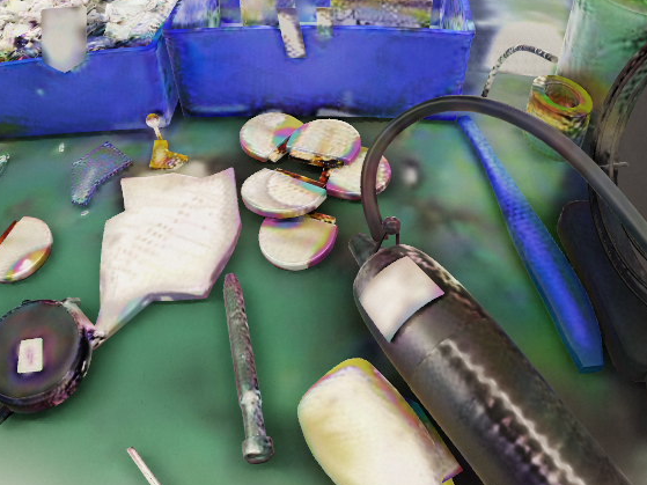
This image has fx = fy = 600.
Give the depth of the white paper sheet at (156,241) relative to the camera. In m, please. 0.240 meters
Looking at this photo, would you say the spot at pixel (207,9) is nearer to the camera than the black round housing at (60,346)? True or false? false
which of the spot at pixel (82,95) and the spot at pixel (225,257) does the camera see from farther away the spot at pixel (82,95)
Give the 3D distance separating the black round housing at (60,346) and the white paper sheet at (156,241). In m, please. 0.060 meters
